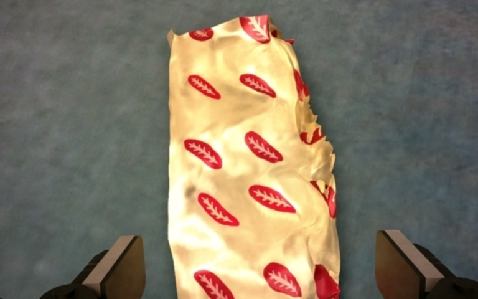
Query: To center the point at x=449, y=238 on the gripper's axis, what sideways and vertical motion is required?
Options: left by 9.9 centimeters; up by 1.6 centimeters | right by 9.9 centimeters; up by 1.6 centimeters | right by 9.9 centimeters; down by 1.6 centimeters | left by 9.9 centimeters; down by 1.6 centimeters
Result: right by 9.9 centimeters; down by 1.6 centimeters
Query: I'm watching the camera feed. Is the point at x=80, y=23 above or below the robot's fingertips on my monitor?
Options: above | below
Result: above
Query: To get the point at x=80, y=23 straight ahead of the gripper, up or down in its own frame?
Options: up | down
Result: up
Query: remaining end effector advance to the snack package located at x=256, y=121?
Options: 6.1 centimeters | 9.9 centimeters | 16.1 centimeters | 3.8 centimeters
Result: 6.1 centimeters
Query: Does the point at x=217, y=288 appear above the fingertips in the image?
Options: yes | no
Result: no
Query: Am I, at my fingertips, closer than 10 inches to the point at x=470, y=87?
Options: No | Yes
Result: Yes
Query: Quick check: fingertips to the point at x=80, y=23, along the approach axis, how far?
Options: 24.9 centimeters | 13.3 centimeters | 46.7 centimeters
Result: 13.3 centimeters
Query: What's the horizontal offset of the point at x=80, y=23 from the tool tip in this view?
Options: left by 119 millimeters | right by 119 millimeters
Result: left by 119 millimeters
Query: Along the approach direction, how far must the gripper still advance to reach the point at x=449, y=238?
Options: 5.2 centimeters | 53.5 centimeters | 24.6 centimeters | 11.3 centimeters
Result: 5.2 centimeters
